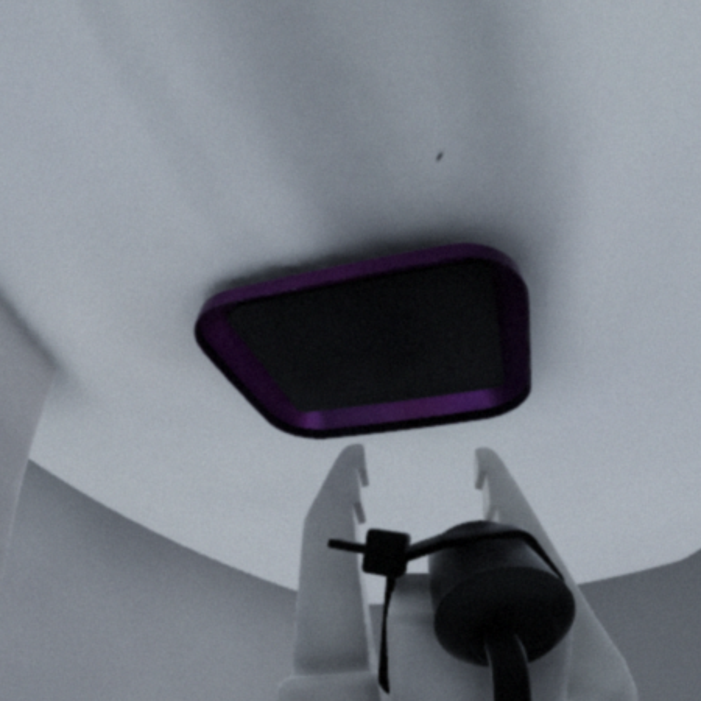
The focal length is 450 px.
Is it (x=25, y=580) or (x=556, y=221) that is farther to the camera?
(x=25, y=580)

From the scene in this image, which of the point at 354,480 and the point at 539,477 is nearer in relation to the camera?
the point at 354,480

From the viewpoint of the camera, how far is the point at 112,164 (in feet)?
0.35

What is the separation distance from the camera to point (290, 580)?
629 millimetres

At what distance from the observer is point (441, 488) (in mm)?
274

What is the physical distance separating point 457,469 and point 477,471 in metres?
0.15

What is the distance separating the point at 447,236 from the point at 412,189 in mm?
18

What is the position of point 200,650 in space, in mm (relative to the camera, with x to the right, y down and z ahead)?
(-231, 430, 537)

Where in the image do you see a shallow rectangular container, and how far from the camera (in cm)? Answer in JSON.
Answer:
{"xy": [281, 337], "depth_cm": 15.6}

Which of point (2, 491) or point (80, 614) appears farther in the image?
point (80, 614)

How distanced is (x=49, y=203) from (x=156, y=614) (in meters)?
0.55

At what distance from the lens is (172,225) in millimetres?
123

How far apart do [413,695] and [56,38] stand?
0.14 meters

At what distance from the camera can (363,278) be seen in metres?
0.13

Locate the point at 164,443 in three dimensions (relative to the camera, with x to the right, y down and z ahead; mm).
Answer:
(-109, 53, 246)

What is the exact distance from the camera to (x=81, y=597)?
0.38 metres

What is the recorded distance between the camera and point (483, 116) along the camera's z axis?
91mm

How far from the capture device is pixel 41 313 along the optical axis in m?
0.16
